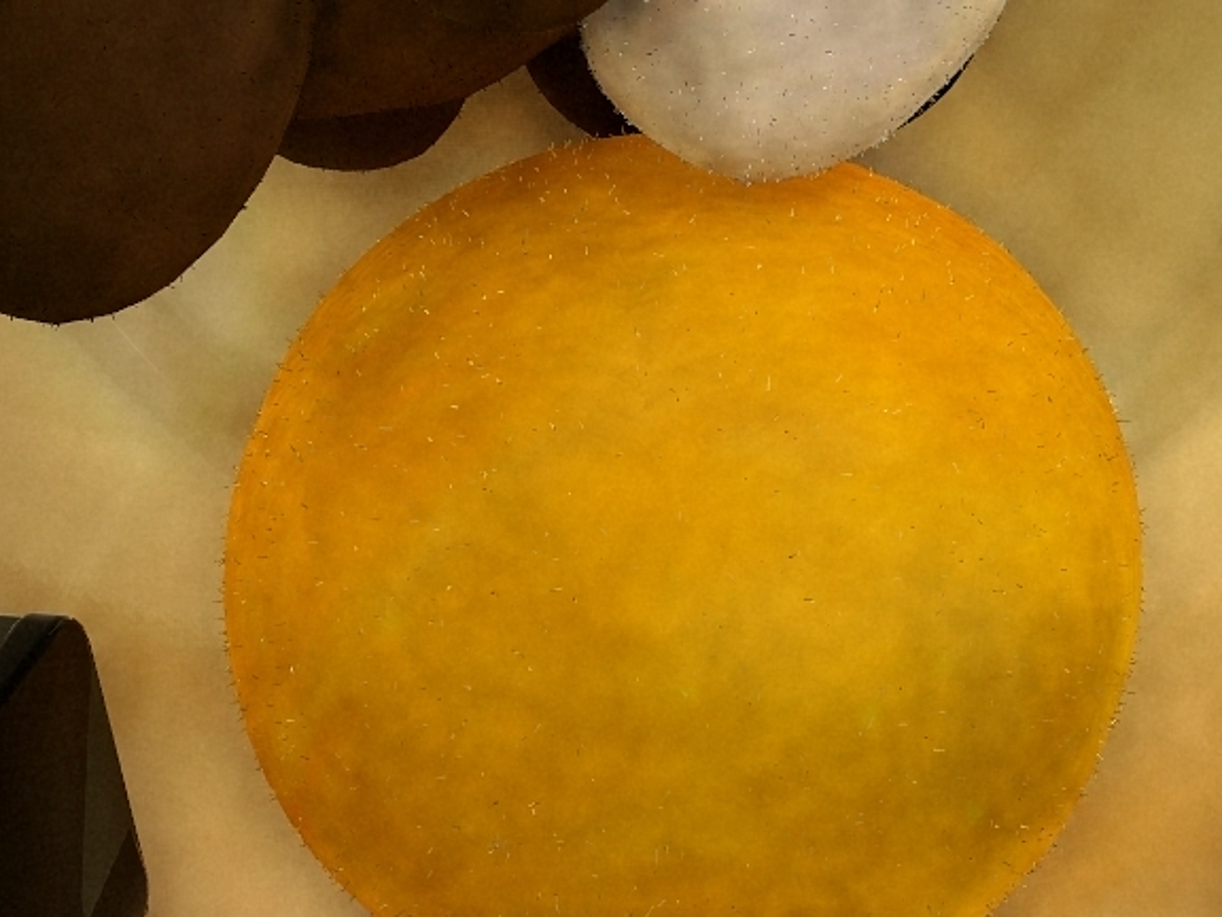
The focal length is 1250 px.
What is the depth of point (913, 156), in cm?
10.7
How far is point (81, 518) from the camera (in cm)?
10.6
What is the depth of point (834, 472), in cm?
6.6
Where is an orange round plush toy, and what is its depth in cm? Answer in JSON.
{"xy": [516, 652], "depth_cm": 6.5}
